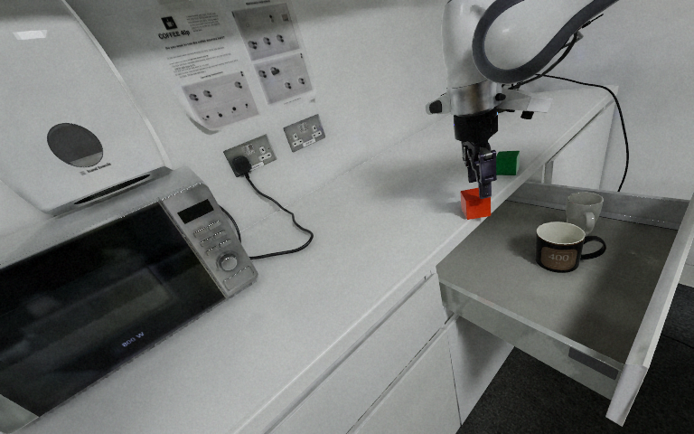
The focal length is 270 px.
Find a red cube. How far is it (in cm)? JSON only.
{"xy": [469, 198], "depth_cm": 57.0}
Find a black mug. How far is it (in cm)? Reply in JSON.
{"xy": [549, 255], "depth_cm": 62.8}
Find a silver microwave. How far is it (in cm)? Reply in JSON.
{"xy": [154, 258], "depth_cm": 46.9}
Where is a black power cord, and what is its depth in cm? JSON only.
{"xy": [238, 164], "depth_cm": 79.4}
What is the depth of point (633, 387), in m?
0.363
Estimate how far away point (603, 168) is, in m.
1.225
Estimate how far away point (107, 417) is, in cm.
41.7
